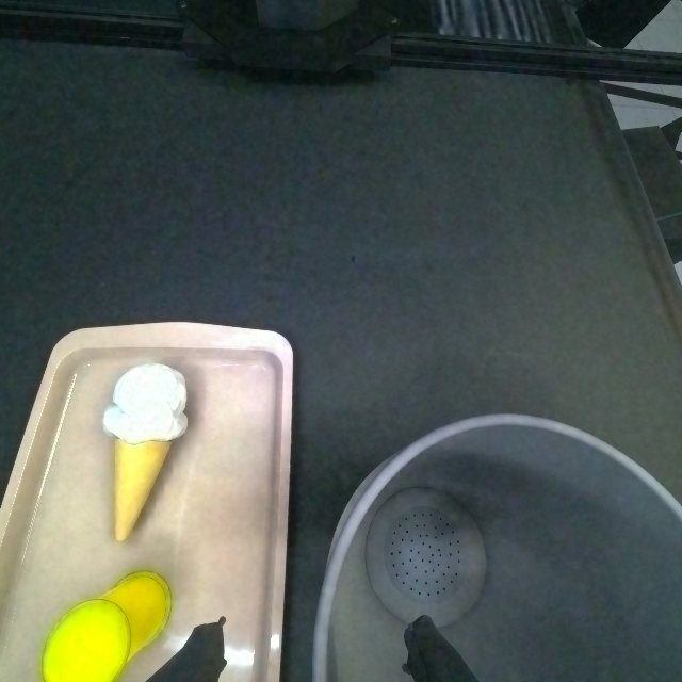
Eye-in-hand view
- Where does the surface at 295,450 sit, left or right, with respect to the gripper?
- Left.
- how much up/down does the arm need to go, in the gripper's frame, to face the yellow cylinder at 92,646 straight on
- Down 45 mm.
- From where the fingers are now, what move reaches the surface at 630,239? Give all three directions.
- Right 251 mm, then up 112 mm, then forward 226 mm.
- need to line the fingers up with the yellow cylinder at 92,646, which way, left or right?
- Left.
- Along the gripper's pointing direction, how far is the fingertip plane from the yellow cylinder at 92,646?
- 24 mm.
- The surface at 47,227 — left of the gripper or not? (yes/no)
- Yes.
- which way in the cam pic up or down so the jaws face the surface at 47,227
- Up.
- In gripper-forward terms, how far away is the surface at 47,227 from the tips?
- 194 mm.
